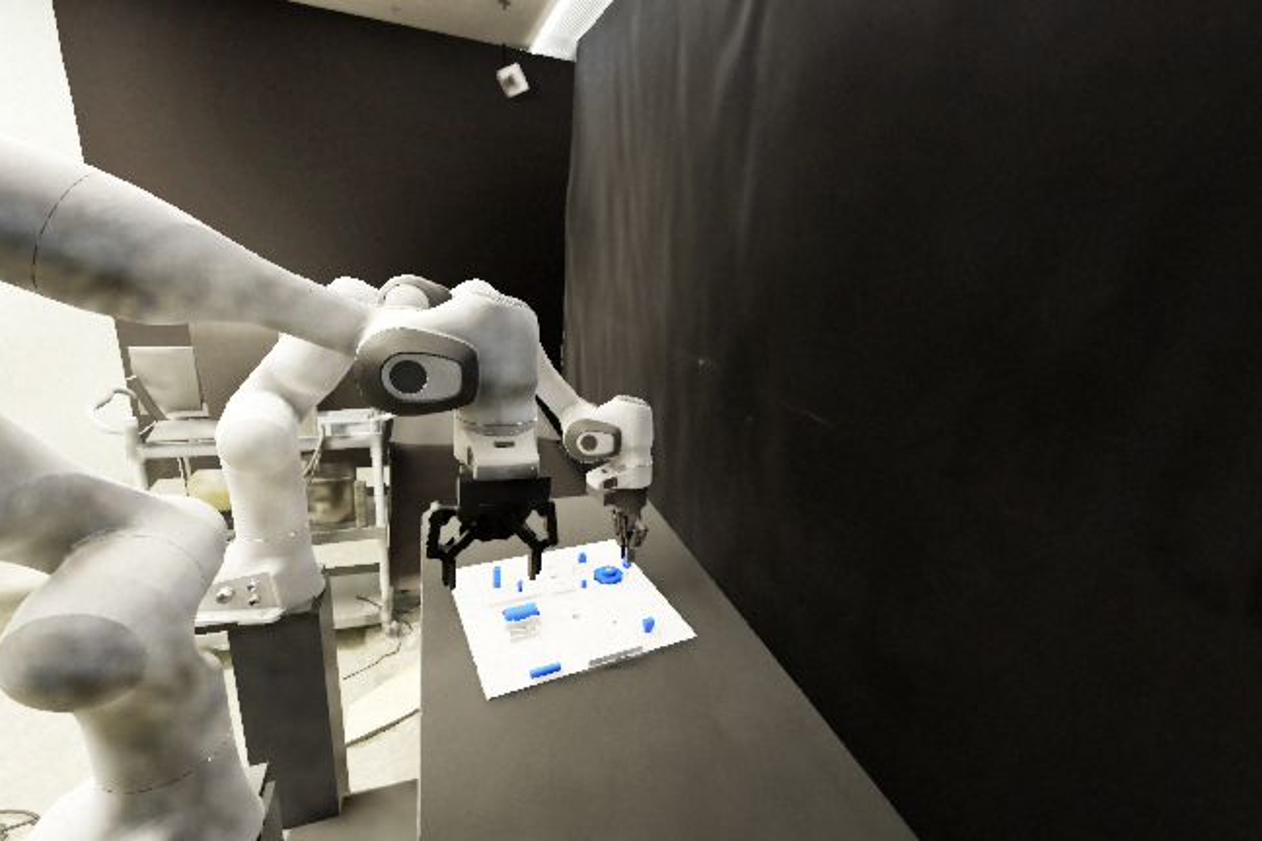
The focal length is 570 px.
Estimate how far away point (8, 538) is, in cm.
47.1
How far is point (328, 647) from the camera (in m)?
1.126
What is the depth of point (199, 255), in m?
0.476
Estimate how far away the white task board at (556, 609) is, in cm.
114.3
